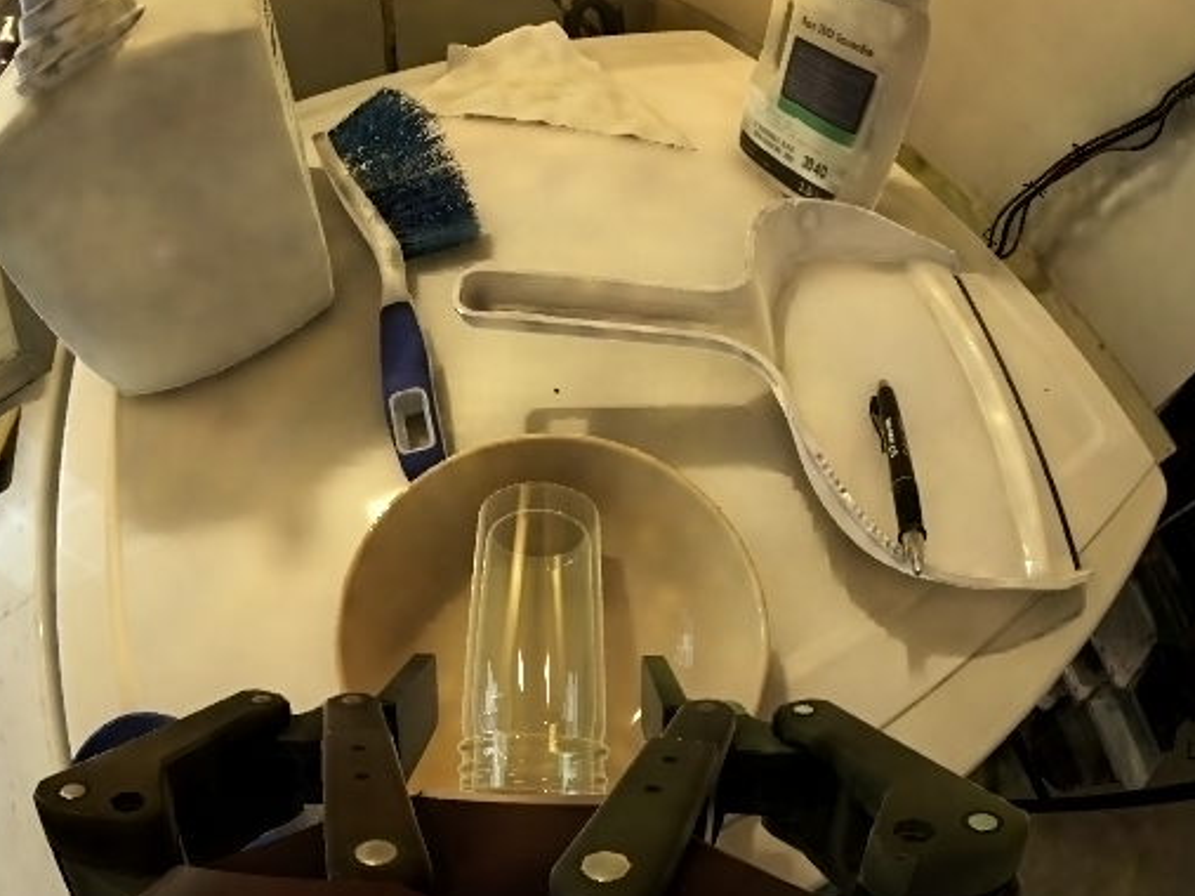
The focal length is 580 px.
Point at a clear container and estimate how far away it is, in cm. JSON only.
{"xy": [548, 725], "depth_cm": 14.7}
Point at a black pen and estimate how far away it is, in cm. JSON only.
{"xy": [899, 484], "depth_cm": 20.5}
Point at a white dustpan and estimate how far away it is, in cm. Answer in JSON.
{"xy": [1005, 519], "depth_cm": 24.5}
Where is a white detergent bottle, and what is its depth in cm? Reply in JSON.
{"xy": [828, 123], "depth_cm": 30.5}
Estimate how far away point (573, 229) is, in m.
0.345
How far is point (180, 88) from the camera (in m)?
0.156
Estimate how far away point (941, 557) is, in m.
0.236
